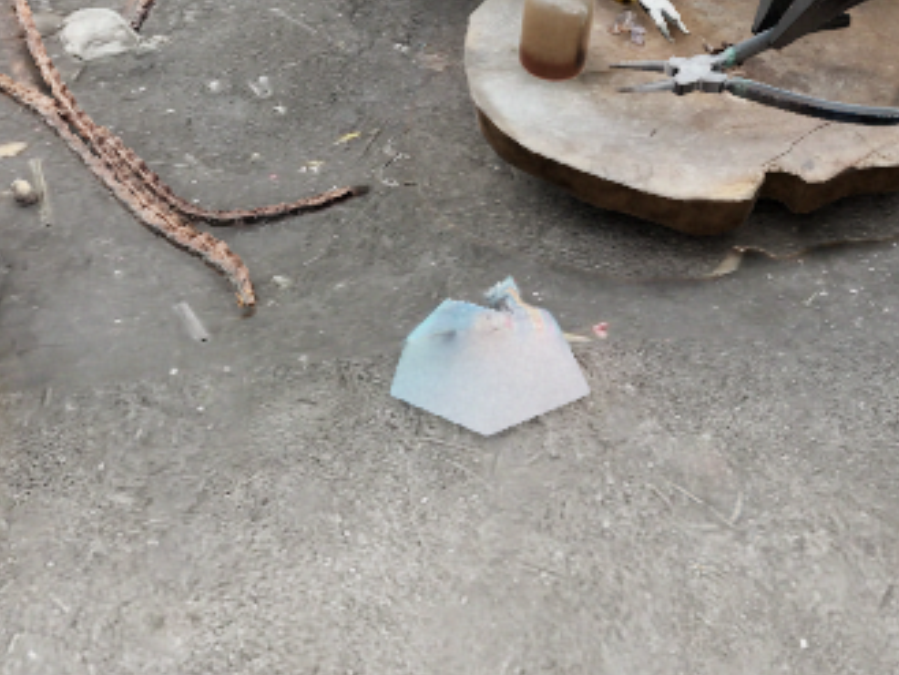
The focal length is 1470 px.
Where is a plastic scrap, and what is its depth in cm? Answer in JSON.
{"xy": [460, 348], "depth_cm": 77.8}
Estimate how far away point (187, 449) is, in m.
0.742
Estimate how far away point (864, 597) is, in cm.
70.3
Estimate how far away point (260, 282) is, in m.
0.837
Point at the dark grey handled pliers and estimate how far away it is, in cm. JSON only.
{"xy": [681, 80], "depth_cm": 80.9}
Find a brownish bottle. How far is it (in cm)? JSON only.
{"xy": [569, 6], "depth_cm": 82.5}
